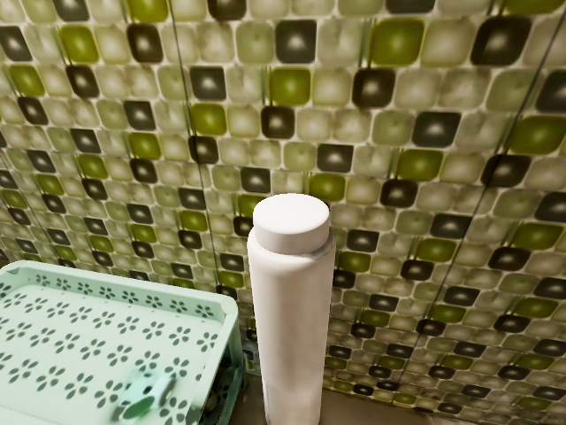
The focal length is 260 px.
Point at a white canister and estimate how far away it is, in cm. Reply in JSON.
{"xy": [281, 283], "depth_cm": 21.2}
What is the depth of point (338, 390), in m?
0.418
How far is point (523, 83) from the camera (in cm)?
17.3
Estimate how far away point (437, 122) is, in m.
0.195
